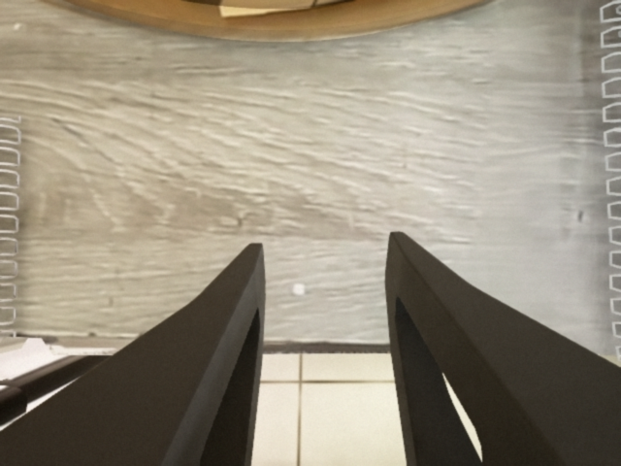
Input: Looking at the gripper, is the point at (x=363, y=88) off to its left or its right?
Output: Should be right.
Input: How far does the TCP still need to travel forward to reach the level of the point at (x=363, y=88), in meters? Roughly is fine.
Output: Roughly 0.11 meters.
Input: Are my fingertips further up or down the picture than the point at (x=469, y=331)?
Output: The fingertips are further up in the picture.
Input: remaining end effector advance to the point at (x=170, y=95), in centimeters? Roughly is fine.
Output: The point at (x=170, y=95): 11 centimeters.
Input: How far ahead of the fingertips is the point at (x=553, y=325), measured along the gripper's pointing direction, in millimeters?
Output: About 47 millimeters.
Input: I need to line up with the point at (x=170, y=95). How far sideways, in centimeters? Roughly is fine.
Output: Probably 6 centimeters to the left.
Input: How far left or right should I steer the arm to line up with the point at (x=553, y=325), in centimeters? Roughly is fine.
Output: Roughly 9 centimeters to the right for the point at (x=553, y=325).
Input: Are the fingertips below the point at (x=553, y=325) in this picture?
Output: No.
